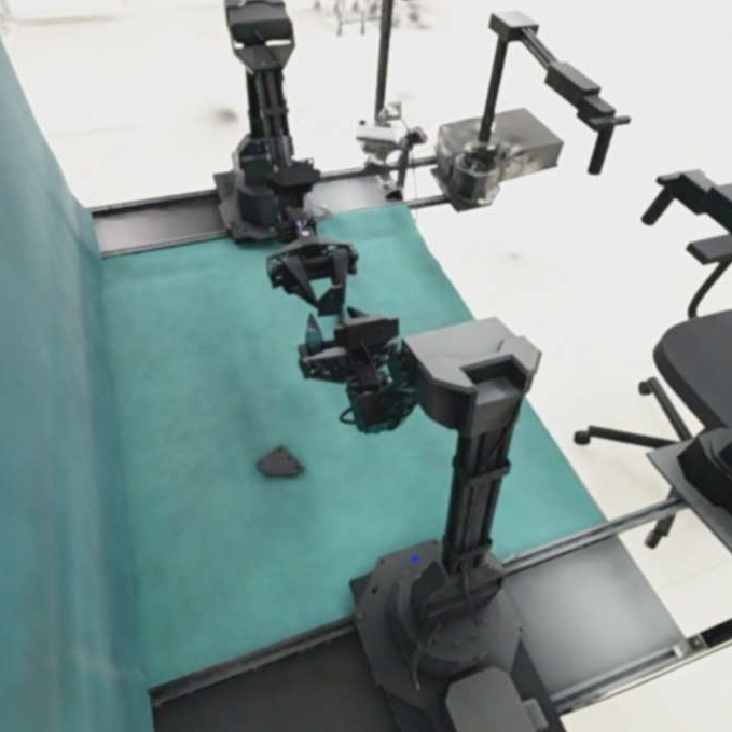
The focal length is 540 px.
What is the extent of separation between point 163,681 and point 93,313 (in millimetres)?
661

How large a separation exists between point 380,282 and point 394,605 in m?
0.688

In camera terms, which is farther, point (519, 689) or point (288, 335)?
point (288, 335)

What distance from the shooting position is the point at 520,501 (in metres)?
0.842

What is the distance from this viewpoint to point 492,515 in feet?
1.649

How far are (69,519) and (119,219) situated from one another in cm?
83.6

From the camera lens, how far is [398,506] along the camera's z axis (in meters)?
0.823

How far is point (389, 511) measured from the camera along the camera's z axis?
81.6 cm

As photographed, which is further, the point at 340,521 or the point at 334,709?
the point at 340,521

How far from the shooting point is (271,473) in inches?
32.93

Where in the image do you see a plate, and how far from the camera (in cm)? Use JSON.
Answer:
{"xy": [271, 466], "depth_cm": 84.5}

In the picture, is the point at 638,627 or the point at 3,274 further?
the point at 638,627

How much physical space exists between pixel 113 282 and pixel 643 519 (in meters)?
1.057

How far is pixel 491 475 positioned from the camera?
44.8cm

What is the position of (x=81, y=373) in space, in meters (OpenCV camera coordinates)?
(-0.447, 0.012, 0.836)

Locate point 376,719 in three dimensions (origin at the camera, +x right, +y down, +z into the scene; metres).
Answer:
(0.013, 0.430, 0.643)

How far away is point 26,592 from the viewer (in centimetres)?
46.4

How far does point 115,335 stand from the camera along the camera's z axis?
1.004 meters
